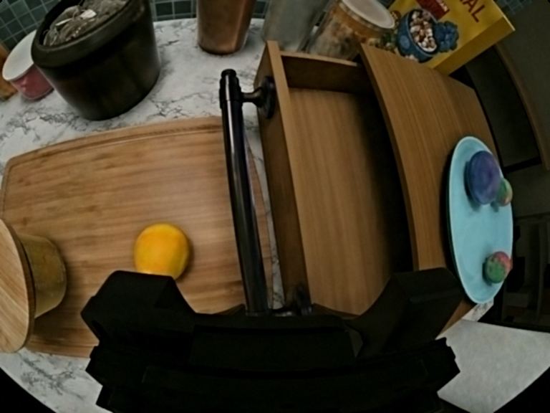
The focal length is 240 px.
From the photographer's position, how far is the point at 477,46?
0.22 m

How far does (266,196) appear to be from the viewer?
31.0cm

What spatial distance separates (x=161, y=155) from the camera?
0.26m

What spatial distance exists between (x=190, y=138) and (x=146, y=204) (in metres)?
0.10

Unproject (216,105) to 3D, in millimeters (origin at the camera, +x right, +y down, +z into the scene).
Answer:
(-84, -145, 311)

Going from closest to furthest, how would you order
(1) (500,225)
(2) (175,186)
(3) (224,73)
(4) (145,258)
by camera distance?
(4) (145,258)
(3) (224,73)
(2) (175,186)
(1) (500,225)

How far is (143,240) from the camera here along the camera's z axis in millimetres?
204

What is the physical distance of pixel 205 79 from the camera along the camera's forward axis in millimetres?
313

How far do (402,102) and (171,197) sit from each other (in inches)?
12.22

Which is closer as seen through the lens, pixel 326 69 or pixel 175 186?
pixel 175 186

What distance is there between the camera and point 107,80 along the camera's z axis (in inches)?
7.83

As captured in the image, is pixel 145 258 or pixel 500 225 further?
pixel 500 225

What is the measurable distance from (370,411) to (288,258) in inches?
8.40

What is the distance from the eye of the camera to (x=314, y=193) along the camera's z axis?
1.013ft

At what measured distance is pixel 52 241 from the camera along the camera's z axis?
0.21 m

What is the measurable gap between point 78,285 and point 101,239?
0.07 m

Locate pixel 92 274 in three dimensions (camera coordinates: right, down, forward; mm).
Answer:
(-223, 84, 219)

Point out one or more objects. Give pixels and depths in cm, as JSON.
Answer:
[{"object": "dark round pot", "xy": [92, 77], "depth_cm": 17.8}, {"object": "yellow fruit", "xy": [162, 241], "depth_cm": 20.7}]
